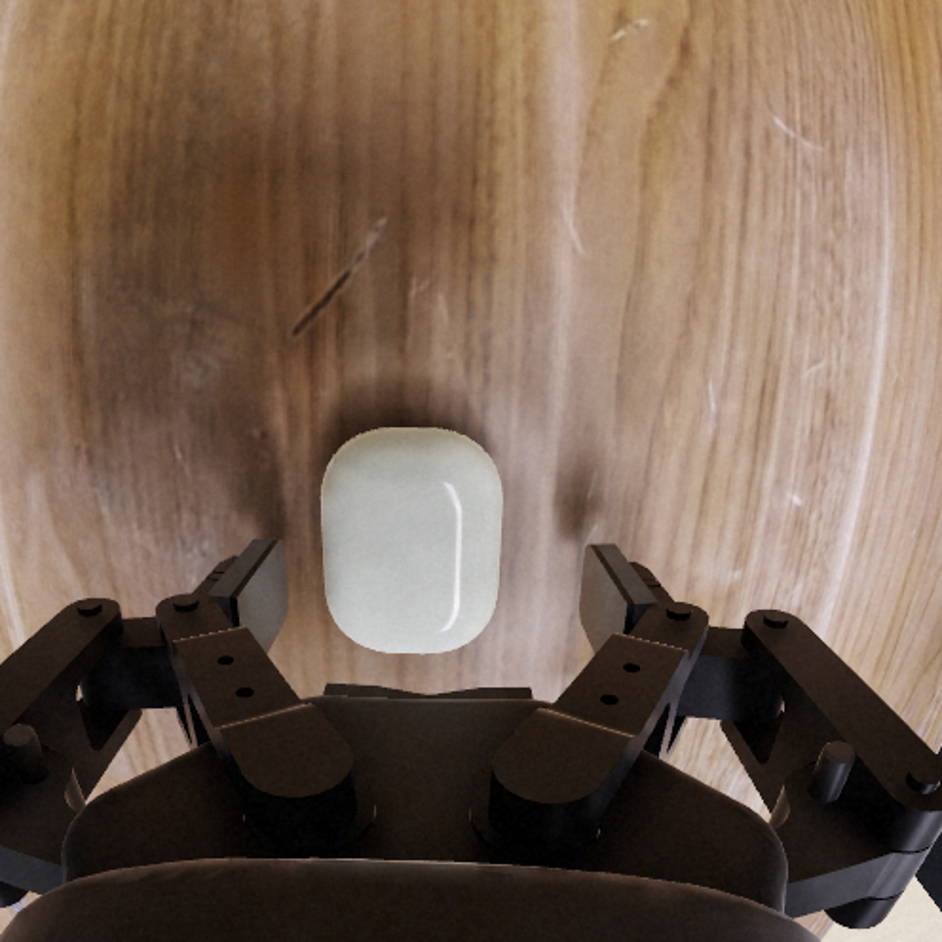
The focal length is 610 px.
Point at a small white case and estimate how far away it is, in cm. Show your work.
Pixel: (397, 534)
Edge pixels: (323, 540), (501, 540)
Span in pixels = 501 - 323 = 178 px
Real span ≈ 4.4 cm
Distance = focal length × real span / span in pixels = 610 × 4.4 / 178 = 15.1 cm
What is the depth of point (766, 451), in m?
0.16
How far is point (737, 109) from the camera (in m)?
0.14
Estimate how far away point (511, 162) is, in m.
0.15
